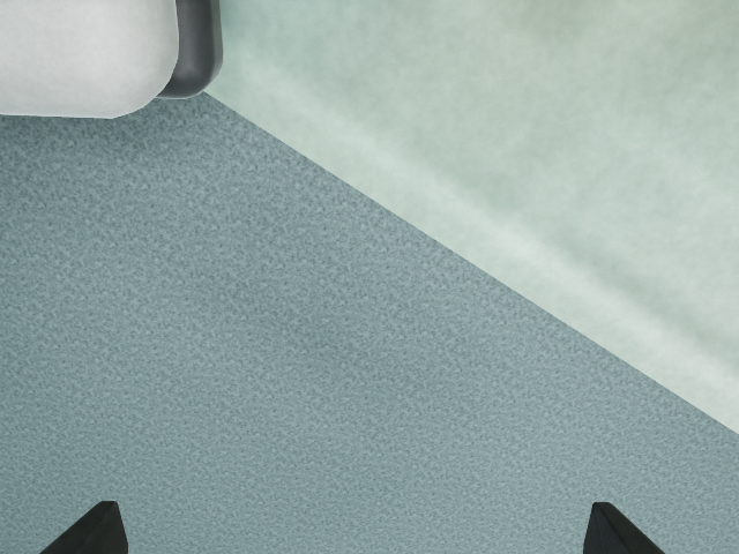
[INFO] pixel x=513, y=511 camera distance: 73 cm.
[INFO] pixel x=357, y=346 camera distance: 64 cm.
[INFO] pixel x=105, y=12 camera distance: 33 cm.
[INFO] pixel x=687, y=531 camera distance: 74 cm.
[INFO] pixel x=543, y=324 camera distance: 62 cm.
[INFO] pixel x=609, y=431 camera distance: 68 cm.
